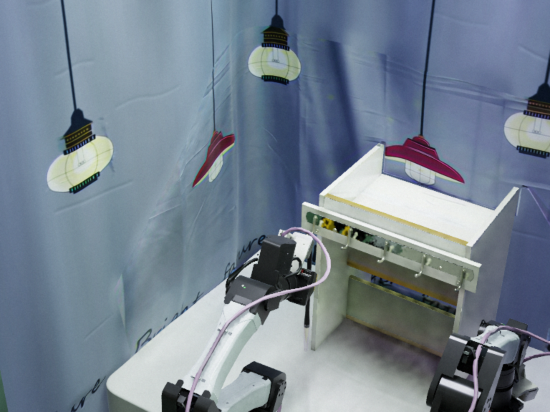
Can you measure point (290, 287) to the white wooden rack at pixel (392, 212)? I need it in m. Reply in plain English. Looks like 0.33 m.
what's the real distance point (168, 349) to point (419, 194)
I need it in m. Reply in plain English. Straight line: 0.65 m.
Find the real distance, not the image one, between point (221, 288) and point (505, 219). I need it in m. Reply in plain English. Around 0.73 m, point to point.
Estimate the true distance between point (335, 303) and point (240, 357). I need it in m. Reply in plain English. Looks like 0.24 m.
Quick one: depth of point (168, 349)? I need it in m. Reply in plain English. 2.14 m, roughly.
